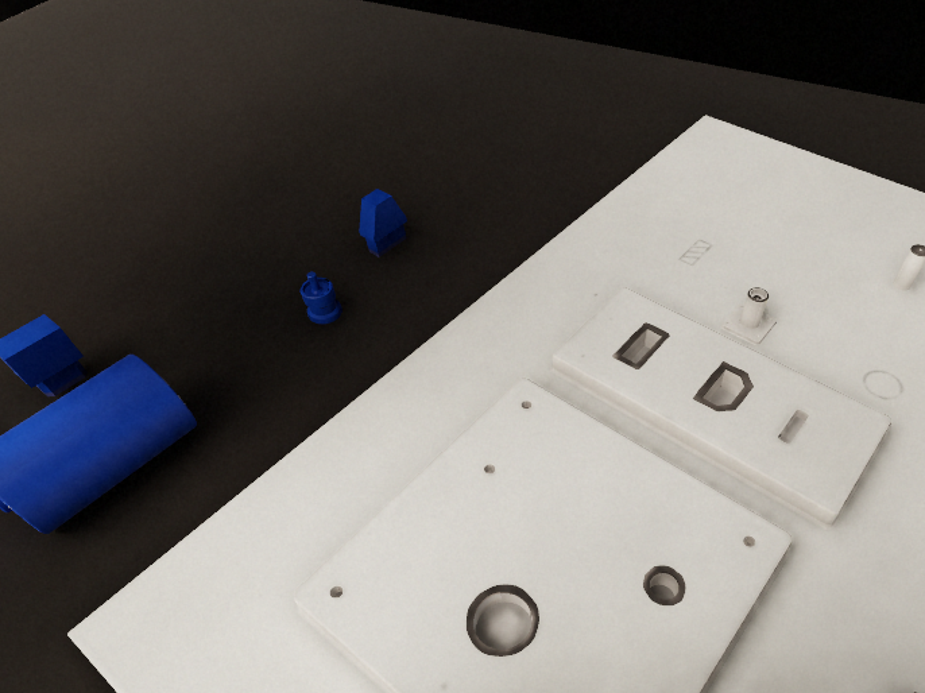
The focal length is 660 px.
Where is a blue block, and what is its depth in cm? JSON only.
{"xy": [375, 219], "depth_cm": 29.9}
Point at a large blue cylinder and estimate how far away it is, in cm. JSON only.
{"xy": [39, 475], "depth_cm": 20.7}
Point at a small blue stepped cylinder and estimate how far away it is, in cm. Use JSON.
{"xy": [317, 289], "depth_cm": 27.9}
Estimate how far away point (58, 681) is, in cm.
19.6
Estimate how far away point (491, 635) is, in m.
0.20
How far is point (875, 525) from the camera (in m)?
0.22
